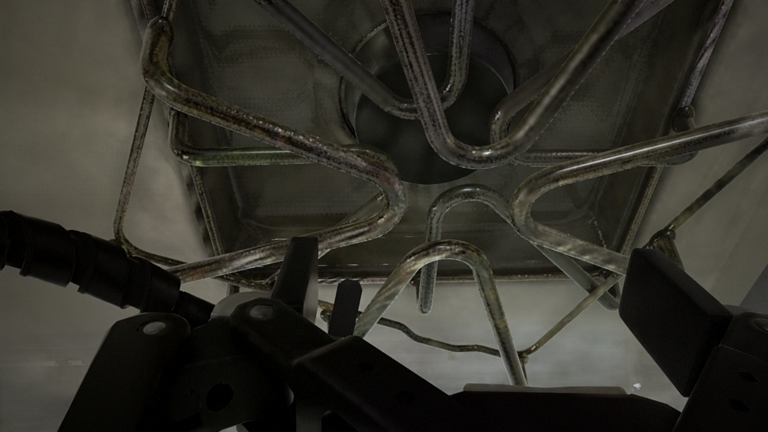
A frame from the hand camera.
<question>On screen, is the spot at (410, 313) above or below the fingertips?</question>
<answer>Below.</answer>
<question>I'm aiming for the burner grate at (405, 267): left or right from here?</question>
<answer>Left.</answer>
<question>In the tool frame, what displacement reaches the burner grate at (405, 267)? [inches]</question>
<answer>Left: 0.6 inches, down: 0.8 inches, forward: 1.4 inches.</answer>
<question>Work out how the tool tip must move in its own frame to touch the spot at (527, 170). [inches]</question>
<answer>Right: 2.1 inches, down: 0.5 inches, forward: 5.1 inches.</answer>
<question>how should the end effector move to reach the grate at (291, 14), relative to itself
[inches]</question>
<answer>Left: 2.1 inches, up: 2.6 inches, forward: 1.5 inches.</answer>
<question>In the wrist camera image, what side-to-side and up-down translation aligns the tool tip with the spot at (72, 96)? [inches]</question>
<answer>Left: 5.9 inches, up: 1.3 inches.</answer>
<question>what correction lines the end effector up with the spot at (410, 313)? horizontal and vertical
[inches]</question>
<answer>Left: 0.2 inches, down: 4.1 inches.</answer>
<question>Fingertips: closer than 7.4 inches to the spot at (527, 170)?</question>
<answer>Yes.</answer>
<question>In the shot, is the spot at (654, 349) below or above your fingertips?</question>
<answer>Below.</answer>
